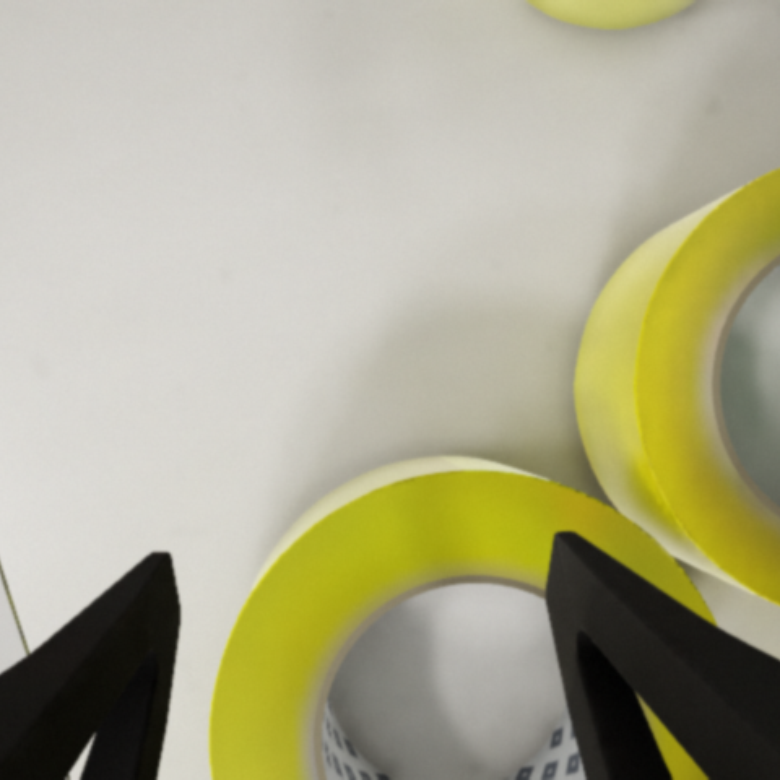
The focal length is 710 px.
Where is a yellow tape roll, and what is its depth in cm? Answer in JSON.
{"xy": [660, 320], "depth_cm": 17.9}
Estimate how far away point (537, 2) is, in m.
0.224
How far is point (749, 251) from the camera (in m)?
0.179
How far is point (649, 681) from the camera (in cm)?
7.8
